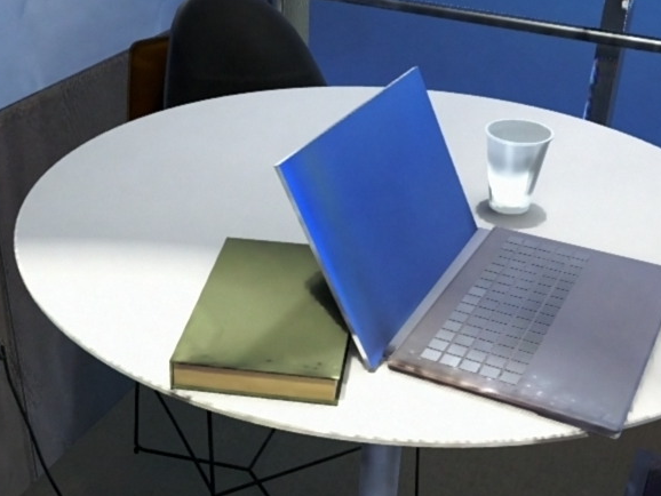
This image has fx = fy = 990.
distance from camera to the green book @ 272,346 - 861 millimeters
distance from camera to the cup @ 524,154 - 1134 millimeters
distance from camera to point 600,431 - 812 millimeters
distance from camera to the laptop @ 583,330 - 937 millimeters
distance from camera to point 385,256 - 932 millimeters
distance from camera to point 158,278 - 1018 millimeters
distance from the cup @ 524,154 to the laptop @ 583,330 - 270 millimeters
